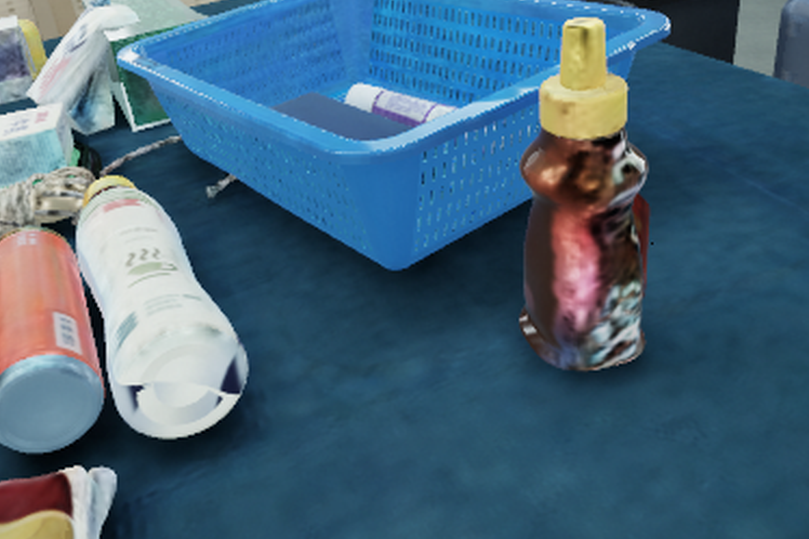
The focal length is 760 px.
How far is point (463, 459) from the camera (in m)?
0.327
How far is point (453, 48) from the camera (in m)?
0.640
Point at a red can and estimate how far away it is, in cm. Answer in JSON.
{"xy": [18, 397], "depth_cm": 35.4}
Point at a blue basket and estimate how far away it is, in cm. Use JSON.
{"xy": [332, 16], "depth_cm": 72.4}
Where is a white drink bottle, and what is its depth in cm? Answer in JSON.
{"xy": [182, 343], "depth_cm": 34.0}
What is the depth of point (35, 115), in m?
0.628
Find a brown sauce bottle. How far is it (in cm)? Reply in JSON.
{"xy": [591, 263], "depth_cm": 33.4}
